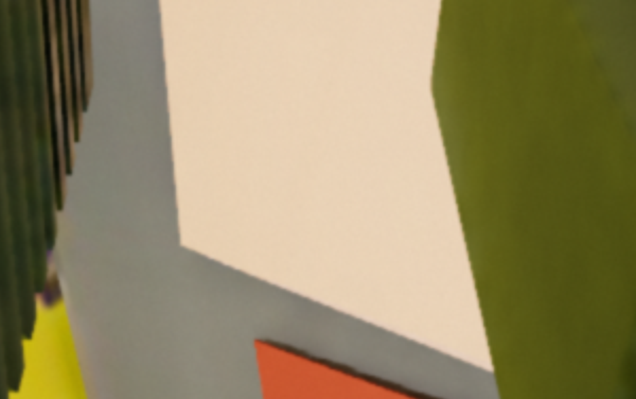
* **measured depth of the point at (x=312, y=395) (metres):** 0.241
* **more distant: the point at (x=94, y=151) or the point at (x=497, y=298):** point at (x=94, y=151)
* **measured depth of the point at (x=280, y=98) (metres):** 0.202
* **the point at (x=418, y=395) distance from viewpoint (metres):** 0.227
* **point-to-point distance the point at (x=280, y=98)–the point at (x=312, y=395) (metres):** 0.069
* **spatial distance the point at (x=170, y=126) to the point at (x=418, y=395) (metres):** 0.068
* **the point at (x=348, y=306) z-depth (metres):** 0.219
* **distance from the point at (x=497, y=298) to the point at (x=94, y=151) (metres):** 0.189
